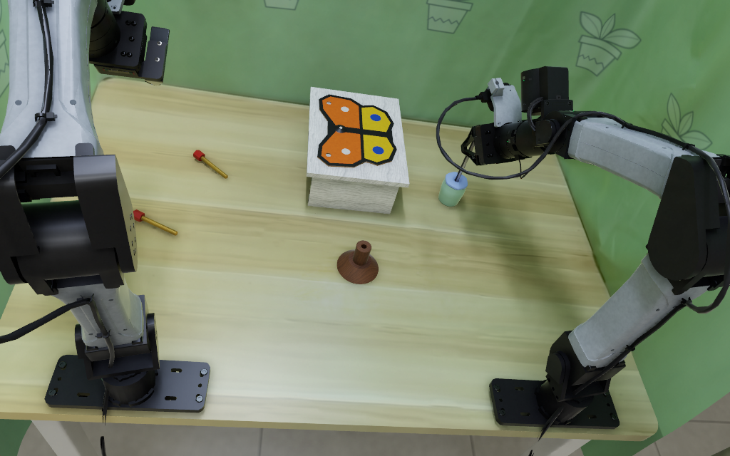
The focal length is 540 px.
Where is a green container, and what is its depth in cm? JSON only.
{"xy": [446, 192], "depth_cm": 106.2}
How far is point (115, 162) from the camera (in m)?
0.372
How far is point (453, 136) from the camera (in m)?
1.243
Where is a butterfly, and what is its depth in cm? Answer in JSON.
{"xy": [357, 125], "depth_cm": 103.5}
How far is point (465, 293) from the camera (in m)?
0.955
